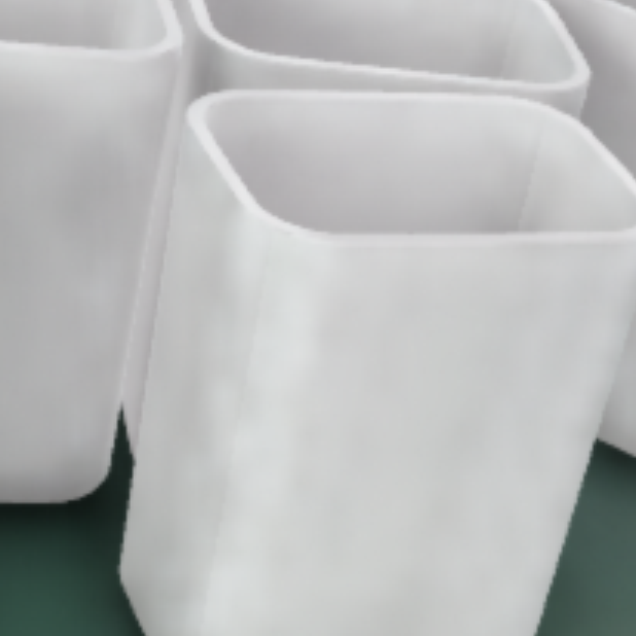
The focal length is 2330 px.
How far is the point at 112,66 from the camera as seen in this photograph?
9.00 inches

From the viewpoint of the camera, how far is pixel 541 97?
24.1 cm

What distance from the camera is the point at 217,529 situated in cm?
22.0

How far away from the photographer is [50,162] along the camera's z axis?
233mm

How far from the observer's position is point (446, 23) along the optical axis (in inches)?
10.49

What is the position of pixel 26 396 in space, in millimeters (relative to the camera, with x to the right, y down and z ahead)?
(-30, 8, 247)

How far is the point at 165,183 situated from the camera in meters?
0.252

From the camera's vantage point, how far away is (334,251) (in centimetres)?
20.4

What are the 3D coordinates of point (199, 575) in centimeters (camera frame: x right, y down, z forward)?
(-1.1, 2.5, 22.4)

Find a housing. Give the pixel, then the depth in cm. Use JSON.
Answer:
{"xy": [344, 424], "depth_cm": 21.5}

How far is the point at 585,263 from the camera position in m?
0.214
